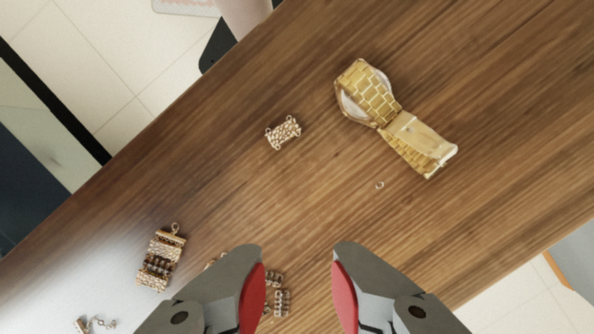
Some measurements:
Question: What's the camera depth reading for the gold wristwatch at column 359, row 81, in cm?
Answer: 15.5 centimeters

Question: Check whether the distance from the camera to the bracelet end bar at column 84, row 330 is below 50 centimeters. Write 1 for yes and 0 for no.
Answer: 1

Question: depth check: the openwork link at column 282, row 298 vs pixel column 361, row 107, which is farther
Answer: the openwork link at column 282, row 298

Question: Let me know the depth of pixel column 390, row 94. [cm]
Answer: 15.8 centimeters

